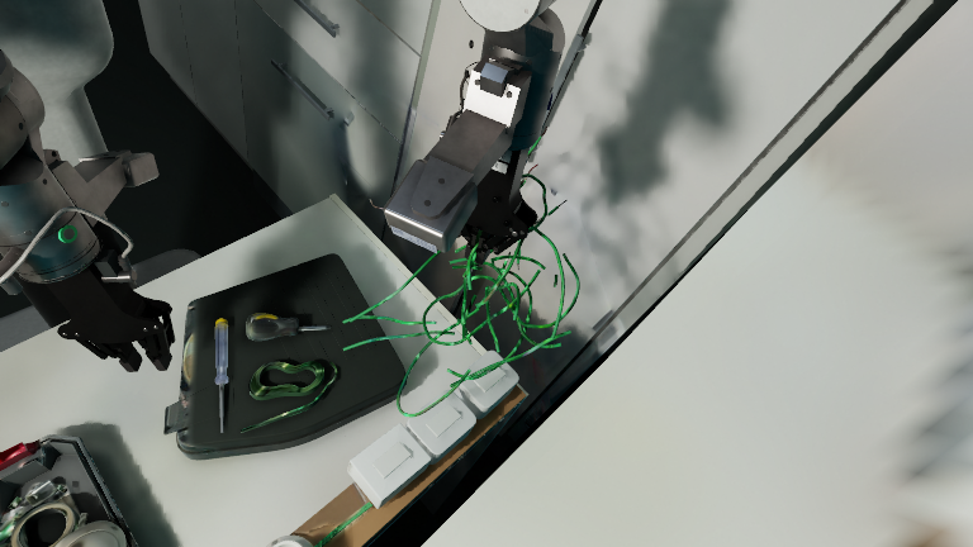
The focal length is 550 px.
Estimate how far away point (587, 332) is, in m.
0.97
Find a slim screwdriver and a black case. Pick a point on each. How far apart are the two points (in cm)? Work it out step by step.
Slim screwdriver: pixel (219, 357), depth ~ 63.2 cm
Black case: pixel (194, 426), depth ~ 59.5 cm
Gap in the image plane ~ 6.9 cm
Depth gap = 63.2 - 59.5 = 3.7 cm
Total distance = sqrt(gap in the image plane**2 + depth gap**2) = sqrt(6.9**2 + 3.7**2) = 7.8 cm
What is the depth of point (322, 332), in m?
0.69
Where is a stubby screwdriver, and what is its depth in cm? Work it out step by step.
Position in the image: (259, 320)
Opposite edges: (245, 326), (330, 326)
Size in pixels = 330 - 245 = 85 px
Actual size ~ 9.9 cm
Distance from the camera = focal length * actual size / size in pixels = 550 * 9.9 / 85 = 64.1 cm
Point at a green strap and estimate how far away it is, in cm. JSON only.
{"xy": [257, 386], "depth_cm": 62.5}
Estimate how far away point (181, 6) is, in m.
1.50
